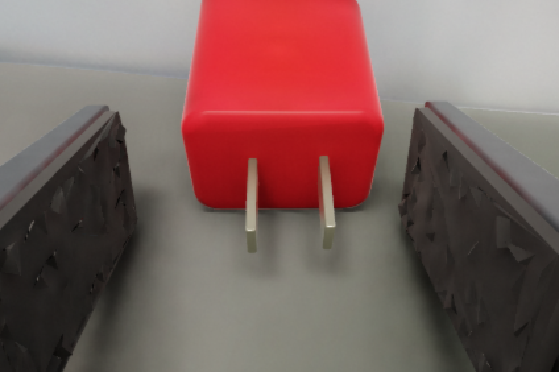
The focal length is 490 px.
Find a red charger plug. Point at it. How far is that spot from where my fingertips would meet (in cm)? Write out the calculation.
Where the fingertips would meet: at (268, 166), depth ≈ 9.2 cm
Red charger plug: at (286, 71), depth ≈ 8.9 cm
Forward = object depth - fingertip depth = 8.9 - 9.2 = -0.3 cm
Right of the fingertips ≈ 0.3 cm
Down from the fingertips ≈ -1.7 cm
Straight-line distance = sqrt(forward^2 + right^2 + down^2) = sqrt((-0.3)^2 + 0.3^2 + (-1.7)^2) = 1.8 cm
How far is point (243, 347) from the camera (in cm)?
8.5
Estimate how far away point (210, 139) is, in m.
0.086
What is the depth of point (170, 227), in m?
0.100
